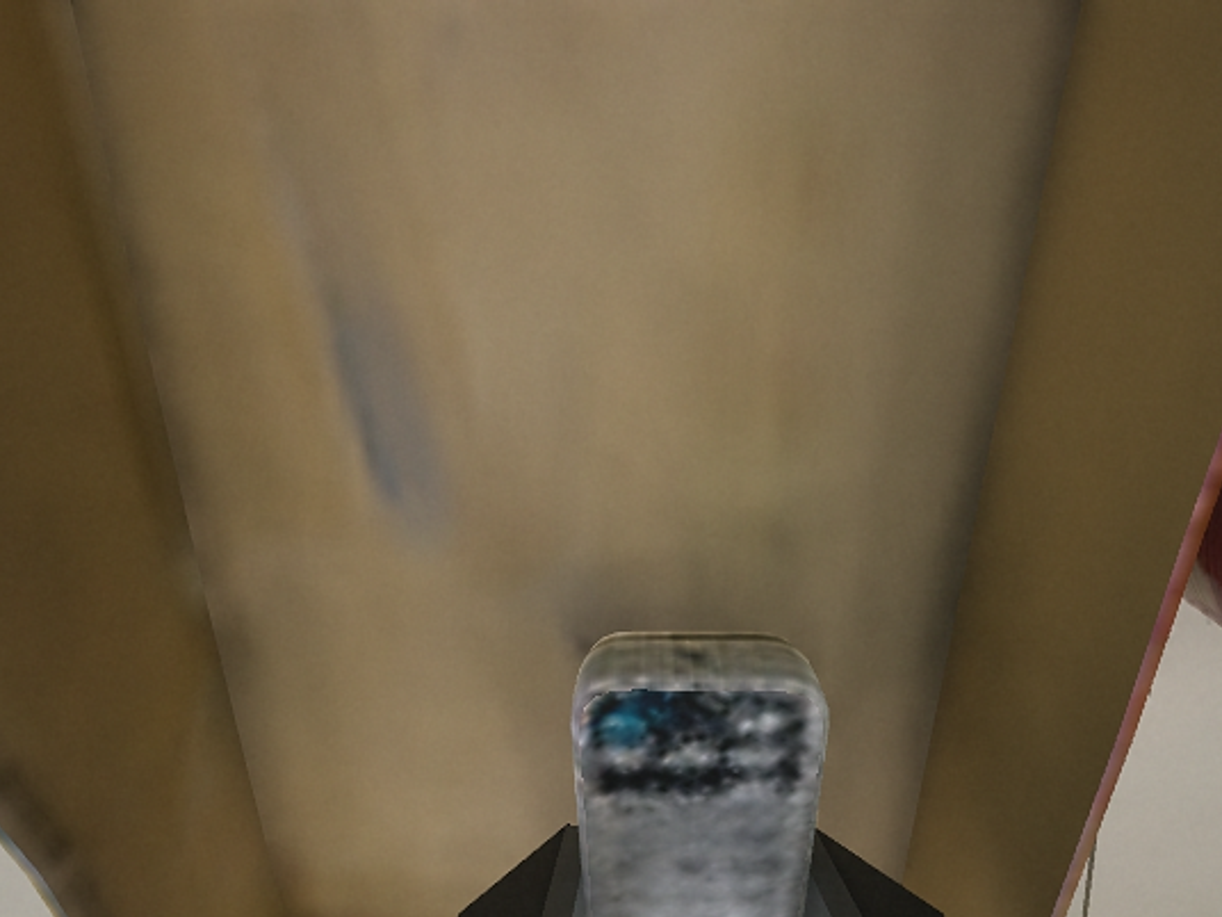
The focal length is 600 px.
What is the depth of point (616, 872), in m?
0.130
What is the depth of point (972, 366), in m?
0.151
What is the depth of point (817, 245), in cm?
14.1
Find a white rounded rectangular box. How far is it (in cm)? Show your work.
Position in the image: (662, 776)
Edge pixels: (577, 808), (818, 808)
Span in the image = 818 - 577 = 241 px
Actual span ~ 5.0 cm
Depth = focal length * actual span / span in the image = 600 * 5.0 / 241 = 12.4 cm
